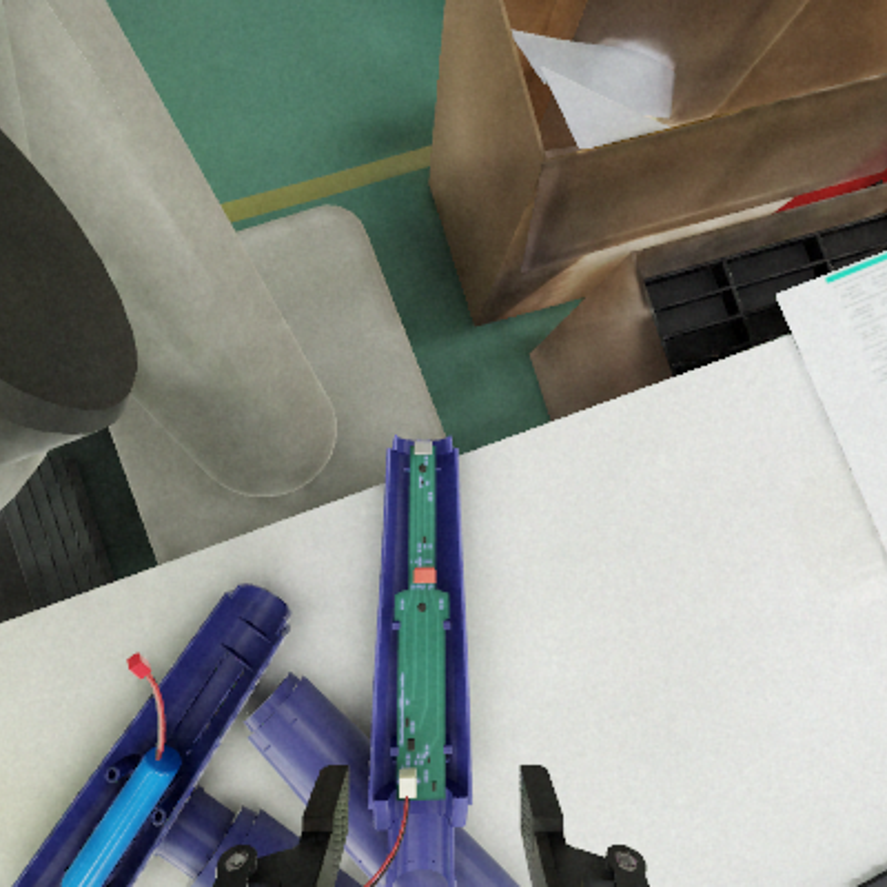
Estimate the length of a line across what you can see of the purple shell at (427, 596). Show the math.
True span: about 16.8 cm
Edge pixels: (416, 869), (434, 439)
Apparent span = sqrt((434 - 416)^2 + (869 - 439)^2) = 430 px
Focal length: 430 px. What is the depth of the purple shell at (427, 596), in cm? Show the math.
Depth = focal length * true span / apparent span = 430 * 16.8 / 430 = 16.8 cm
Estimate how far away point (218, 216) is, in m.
0.370
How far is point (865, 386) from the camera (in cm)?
21.8
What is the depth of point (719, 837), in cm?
19.8
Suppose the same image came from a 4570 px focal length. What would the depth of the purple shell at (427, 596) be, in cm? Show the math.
Depth = focal length * true span / apparent span = 4570 * 16.8 / 430 = 178.5 cm
